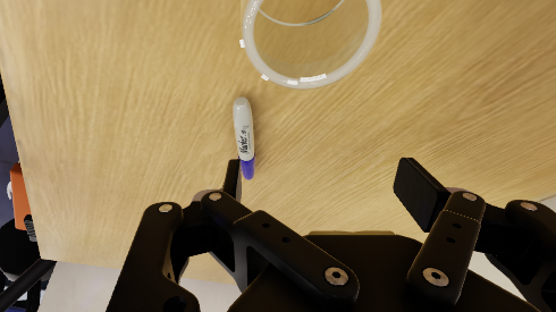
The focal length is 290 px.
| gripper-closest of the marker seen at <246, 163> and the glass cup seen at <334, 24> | The glass cup |
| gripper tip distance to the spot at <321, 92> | 0.14 m |
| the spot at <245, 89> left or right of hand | Left |
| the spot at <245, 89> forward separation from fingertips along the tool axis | 0.14 m |
